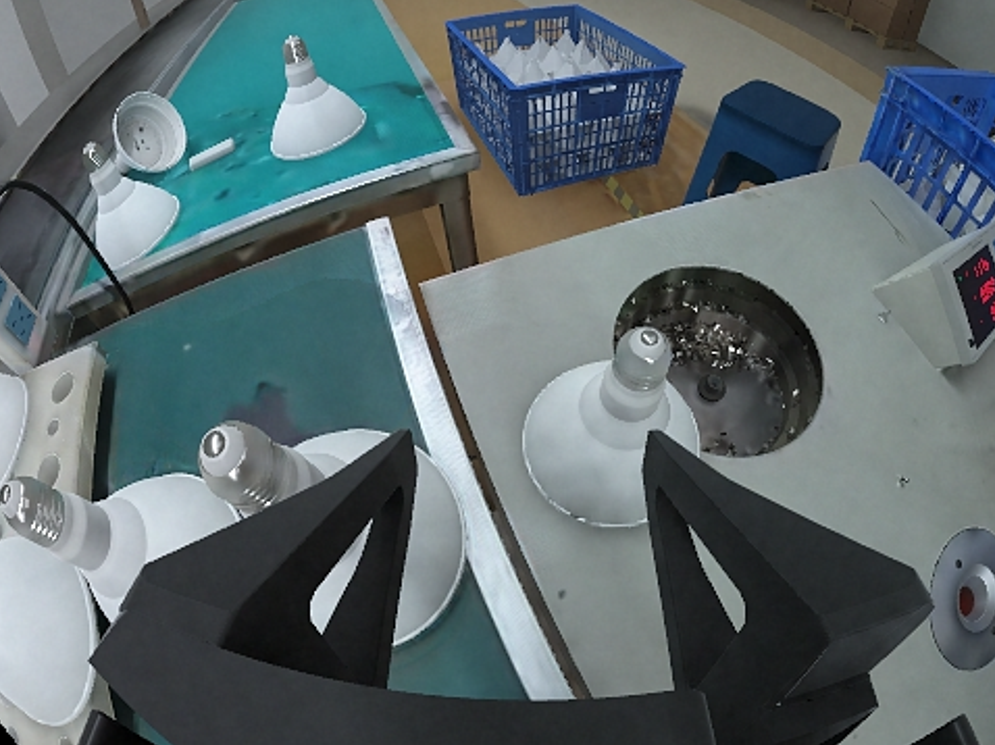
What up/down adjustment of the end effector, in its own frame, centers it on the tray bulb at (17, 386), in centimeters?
The up/down move of the end effector in its own frame that lines it up with the tray bulb at (17, 386) is 5.3 cm down.
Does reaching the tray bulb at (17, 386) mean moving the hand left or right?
Relative to my fingers, the tray bulb at (17, 386) is on my left.
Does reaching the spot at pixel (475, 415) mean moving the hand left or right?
Relative to my fingers, the spot at pixel (475, 415) is on my left.
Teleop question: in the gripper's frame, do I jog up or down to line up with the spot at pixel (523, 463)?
To aim directly at the spot at pixel (523, 463), the end effector must shift, in its own frame, down.
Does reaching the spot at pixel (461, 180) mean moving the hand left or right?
Relative to my fingers, the spot at pixel (461, 180) is on my left.
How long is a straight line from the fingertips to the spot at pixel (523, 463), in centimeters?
The Euclidean distance from the gripper fingertips to the spot at pixel (523, 463) is 19.1 cm.
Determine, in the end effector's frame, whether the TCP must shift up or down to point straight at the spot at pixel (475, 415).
To aim directly at the spot at pixel (475, 415), the end effector must shift, in its own frame, down.
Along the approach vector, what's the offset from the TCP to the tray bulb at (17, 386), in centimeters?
The approach-axis offset between the TCP and the tray bulb at (17, 386) is 6.7 cm.
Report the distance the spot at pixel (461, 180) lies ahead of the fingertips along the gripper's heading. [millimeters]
The along-axis distance from the fingertips to the spot at pixel (461, 180) works out to 396 mm.
